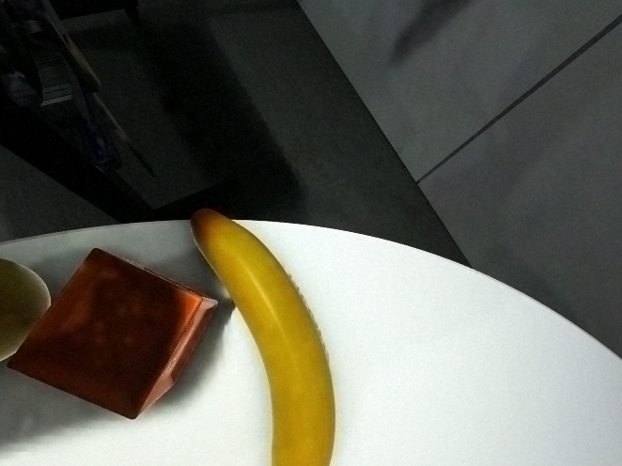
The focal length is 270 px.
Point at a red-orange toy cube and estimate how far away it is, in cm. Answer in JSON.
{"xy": [101, 333], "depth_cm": 11.7}
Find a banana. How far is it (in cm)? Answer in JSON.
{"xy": [257, 293], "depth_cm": 14.8}
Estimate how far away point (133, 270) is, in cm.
12.1
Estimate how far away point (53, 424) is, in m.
0.144
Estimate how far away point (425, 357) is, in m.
0.195
